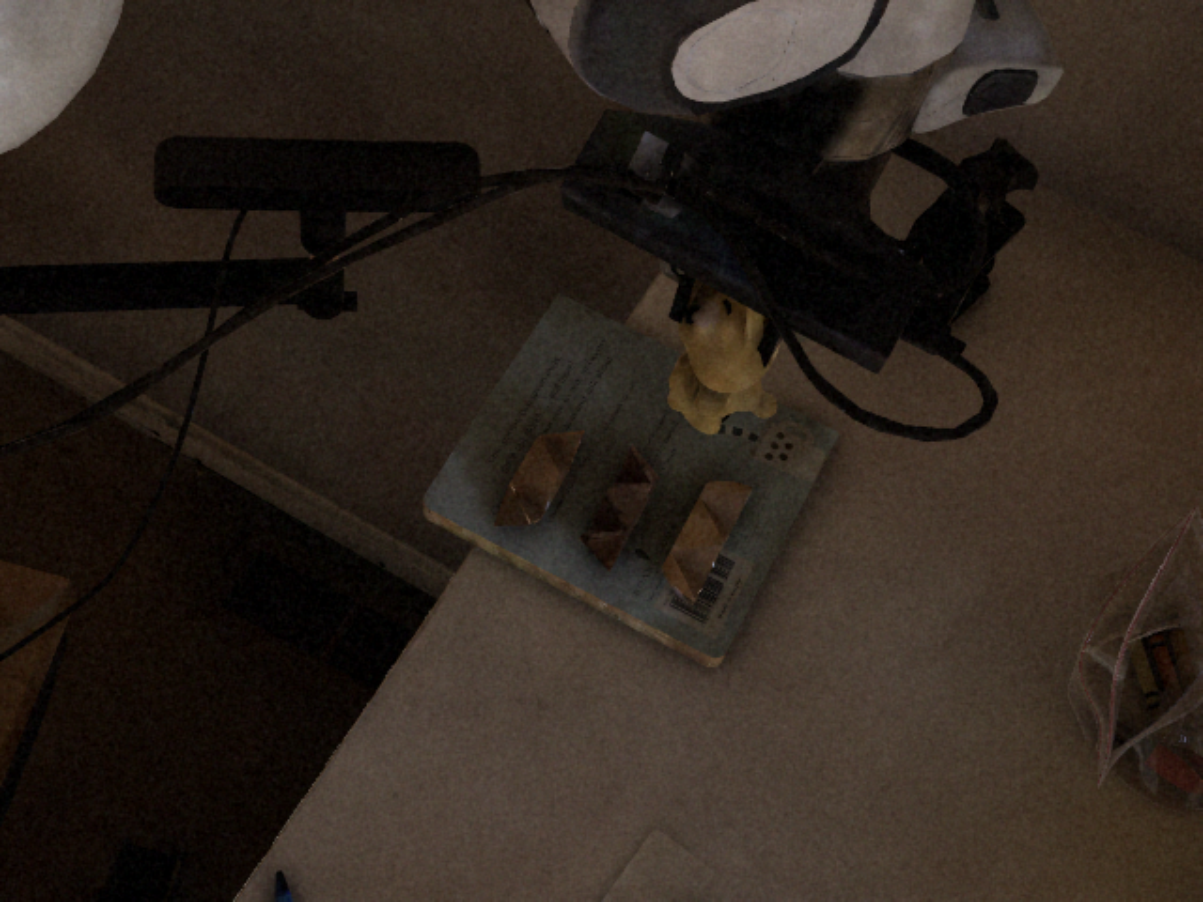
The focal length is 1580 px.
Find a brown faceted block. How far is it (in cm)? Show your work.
Pixel: (551, 455)
Opposite edges: (511, 525), (564, 432)
Apparent span = sqrt((564 - 511)^2 + (525 - 432)^2) = 107 px
Actual span: about 5.9 cm
Depth = focal length * actual span / apparent span = 1580 * 5.9 / 107 = 87.1 cm
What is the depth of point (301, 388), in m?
1.764
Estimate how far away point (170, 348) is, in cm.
185.6
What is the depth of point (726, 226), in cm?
55.5
